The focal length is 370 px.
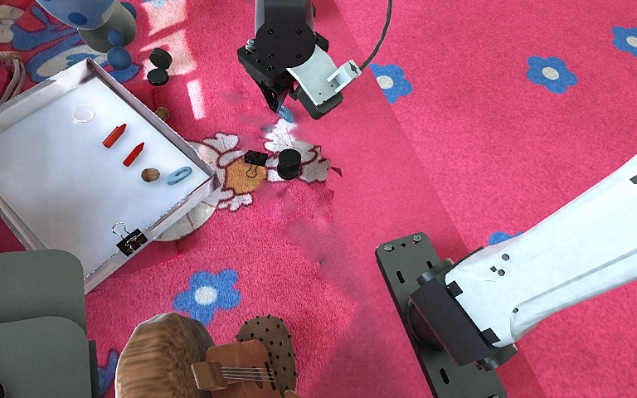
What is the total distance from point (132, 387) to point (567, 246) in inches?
10.09

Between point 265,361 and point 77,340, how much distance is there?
0.316 meters

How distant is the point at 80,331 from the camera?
6.2cm

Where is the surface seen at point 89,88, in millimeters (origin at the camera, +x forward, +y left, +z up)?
(562, 344, 167)

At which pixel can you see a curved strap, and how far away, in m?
(4,54), 0.567 m

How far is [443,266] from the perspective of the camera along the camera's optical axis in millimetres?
316

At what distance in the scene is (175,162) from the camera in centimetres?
51.3

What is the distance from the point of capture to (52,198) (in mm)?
477

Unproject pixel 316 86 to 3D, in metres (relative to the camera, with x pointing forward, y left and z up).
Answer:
(0.434, 0.002, 0.131)

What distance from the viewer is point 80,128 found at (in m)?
0.529

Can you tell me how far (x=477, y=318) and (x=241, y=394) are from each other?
0.584ft

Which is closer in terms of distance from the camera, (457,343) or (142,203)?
(457,343)

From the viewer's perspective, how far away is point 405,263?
443 mm

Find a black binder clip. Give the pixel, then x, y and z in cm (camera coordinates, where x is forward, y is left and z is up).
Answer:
(125, 243), at (42.7, 22.1, -5.1)

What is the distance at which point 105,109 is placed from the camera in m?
0.546

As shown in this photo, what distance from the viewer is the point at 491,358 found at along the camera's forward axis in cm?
29.0

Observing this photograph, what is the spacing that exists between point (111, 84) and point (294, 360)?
18.98 inches

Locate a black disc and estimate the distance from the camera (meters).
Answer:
(287,157), 0.506 meters

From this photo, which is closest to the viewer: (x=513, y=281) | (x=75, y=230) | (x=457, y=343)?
(x=513, y=281)

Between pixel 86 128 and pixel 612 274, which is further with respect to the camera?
pixel 86 128
